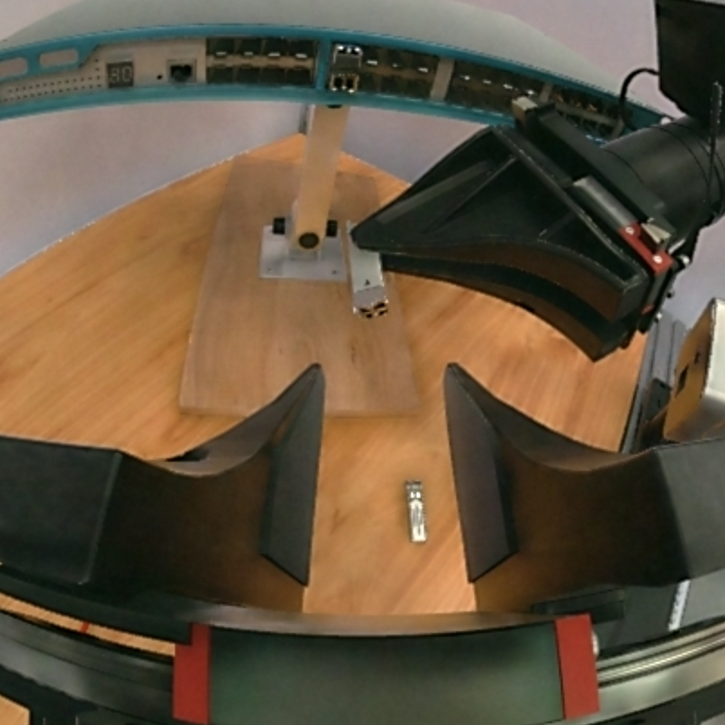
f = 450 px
How far is the point at (123, 365) away from the point at (538, 482) in m?
Answer: approx 0.435 m
Work out how far the point at (541, 307) is from the point at (435, 516). In m, please.
Answer: roughly 0.246 m
Distance of the point at (541, 307) from the lens in m?
Answer: I'd estimate 0.178 m.
The point at (132, 260) to the point at (644, 38), how far in m?
Answer: Looks like 0.734 m.
What is the distance between the camera and the point at (125, 547) in m?
Answer: About 0.036 m.
I'd like the distance from the camera to the point at (123, 365). In m, please.
Answer: It's about 0.409 m away.
Tell me the distance from the camera to the point at (538, 482). In m, please.
Answer: I'd estimate 0.064 m.
